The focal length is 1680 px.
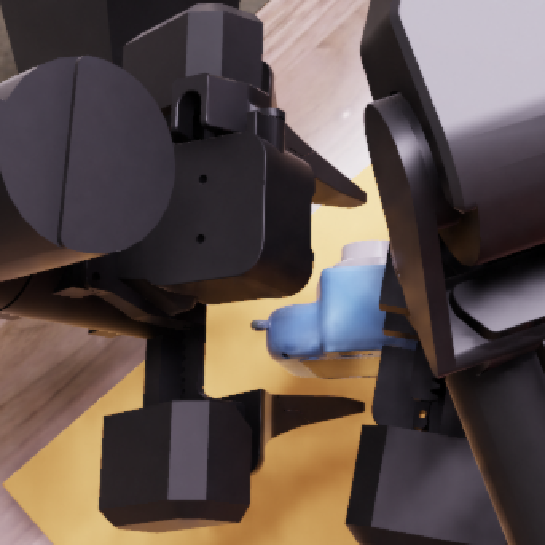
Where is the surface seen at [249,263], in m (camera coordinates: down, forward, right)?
(-0.003, 0.525, -0.007)

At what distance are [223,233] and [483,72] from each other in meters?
0.164

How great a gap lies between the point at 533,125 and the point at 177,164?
18.8 centimetres

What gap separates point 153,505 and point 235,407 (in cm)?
4.3

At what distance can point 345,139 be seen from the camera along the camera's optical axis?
0.778 meters

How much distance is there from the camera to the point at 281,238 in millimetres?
534

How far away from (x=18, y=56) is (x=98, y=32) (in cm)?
31.3

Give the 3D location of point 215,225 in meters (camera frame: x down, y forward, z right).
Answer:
(-0.015, 0.536, -0.018)

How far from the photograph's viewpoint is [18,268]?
0.492 meters

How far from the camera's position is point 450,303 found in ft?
1.416

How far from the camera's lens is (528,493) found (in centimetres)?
44.1

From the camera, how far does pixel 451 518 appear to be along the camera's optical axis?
1.786ft

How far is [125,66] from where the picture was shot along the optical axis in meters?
0.635

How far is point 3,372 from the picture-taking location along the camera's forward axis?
74.6 cm

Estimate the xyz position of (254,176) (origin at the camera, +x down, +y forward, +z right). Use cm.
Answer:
(-3.1, 53.2, -0.6)

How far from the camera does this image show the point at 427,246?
1.325ft
